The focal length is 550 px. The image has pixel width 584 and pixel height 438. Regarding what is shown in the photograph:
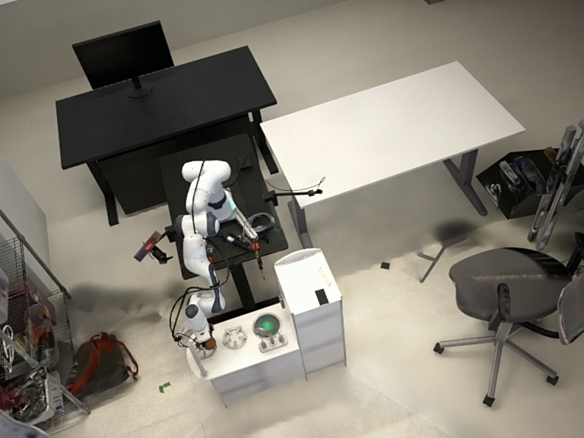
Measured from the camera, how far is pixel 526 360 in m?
3.08

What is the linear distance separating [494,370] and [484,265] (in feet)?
1.95

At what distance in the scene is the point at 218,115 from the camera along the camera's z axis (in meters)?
3.74

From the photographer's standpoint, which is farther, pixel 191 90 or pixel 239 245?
pixel 191 90

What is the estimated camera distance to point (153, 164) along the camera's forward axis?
3.92m

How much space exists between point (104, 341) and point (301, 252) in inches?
59.46

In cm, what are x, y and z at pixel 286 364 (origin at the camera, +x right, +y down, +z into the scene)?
(-3.1, 80.3, 301.1)

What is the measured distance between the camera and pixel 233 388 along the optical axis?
3.03 metres

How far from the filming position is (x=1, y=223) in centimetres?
334.3

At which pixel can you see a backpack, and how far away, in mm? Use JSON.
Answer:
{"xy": [103, 363], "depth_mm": 3283}

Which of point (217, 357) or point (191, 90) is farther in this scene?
point (191, 90)

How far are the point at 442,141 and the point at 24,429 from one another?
271.0 cm

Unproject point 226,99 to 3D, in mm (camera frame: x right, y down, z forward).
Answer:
(-457, -843, 3843)

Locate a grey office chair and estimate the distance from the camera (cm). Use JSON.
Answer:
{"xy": [477, 283], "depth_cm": 295.3}

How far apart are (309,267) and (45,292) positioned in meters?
2.09

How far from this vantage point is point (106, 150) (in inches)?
143.30

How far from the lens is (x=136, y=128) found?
3.75 m

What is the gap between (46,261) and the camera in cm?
394.2

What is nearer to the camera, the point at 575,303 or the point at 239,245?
the point at 575,303
